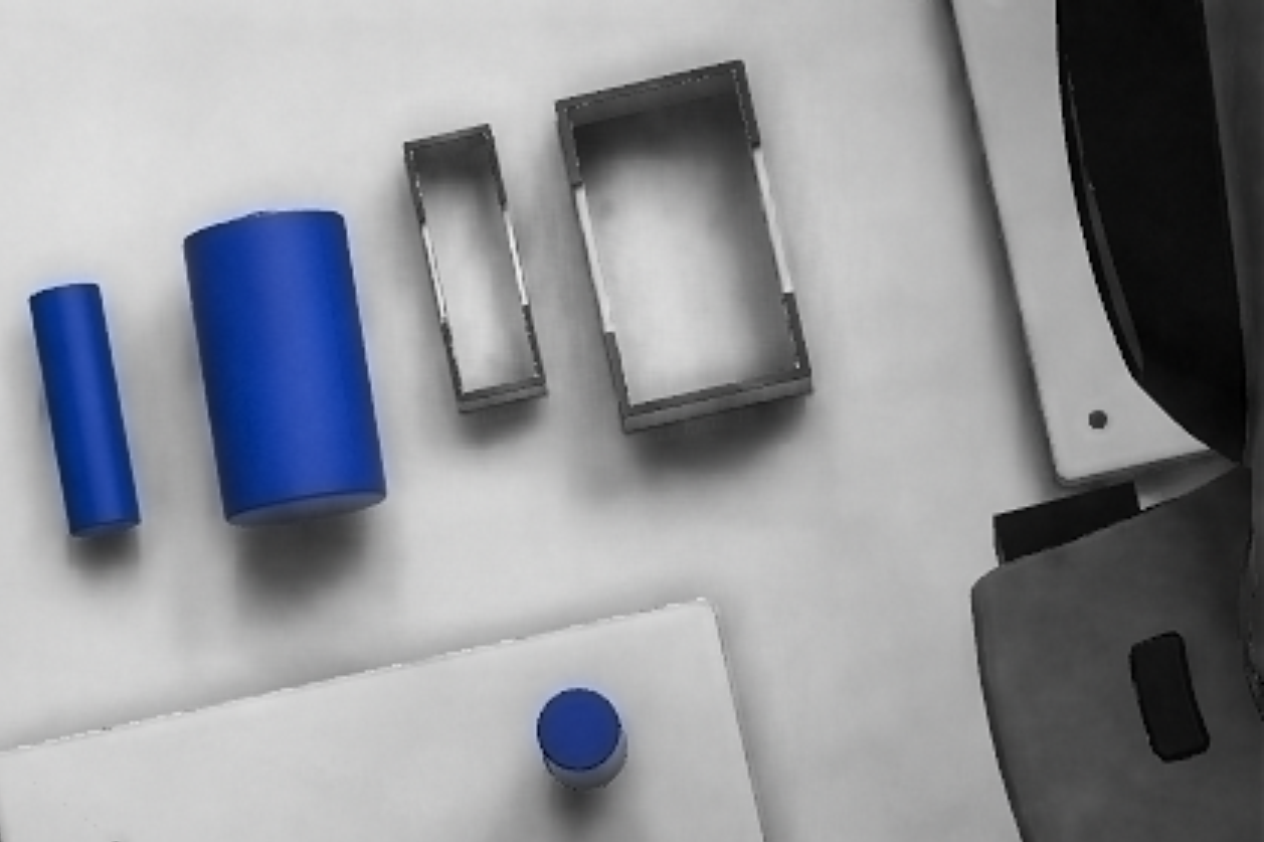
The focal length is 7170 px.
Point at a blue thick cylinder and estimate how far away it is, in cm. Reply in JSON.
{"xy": [303, 300], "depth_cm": 142.9}
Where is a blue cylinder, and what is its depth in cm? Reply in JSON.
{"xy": [592, 722], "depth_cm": 139.9}
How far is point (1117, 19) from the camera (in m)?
1.133
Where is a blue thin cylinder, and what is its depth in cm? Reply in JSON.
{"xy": [61, 324], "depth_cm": 145.2}
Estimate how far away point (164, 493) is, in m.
1.462
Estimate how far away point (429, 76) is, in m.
1.463
